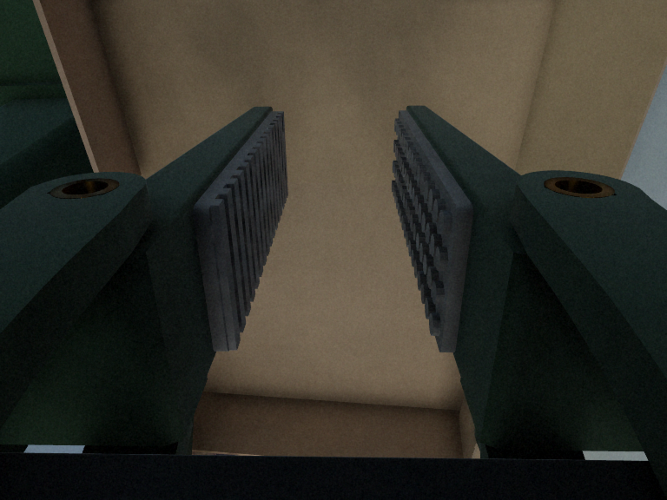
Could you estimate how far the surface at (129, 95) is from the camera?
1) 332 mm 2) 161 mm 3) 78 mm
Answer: 2
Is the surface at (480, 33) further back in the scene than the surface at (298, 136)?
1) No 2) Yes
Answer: 1
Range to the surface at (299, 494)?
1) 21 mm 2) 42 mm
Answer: 1
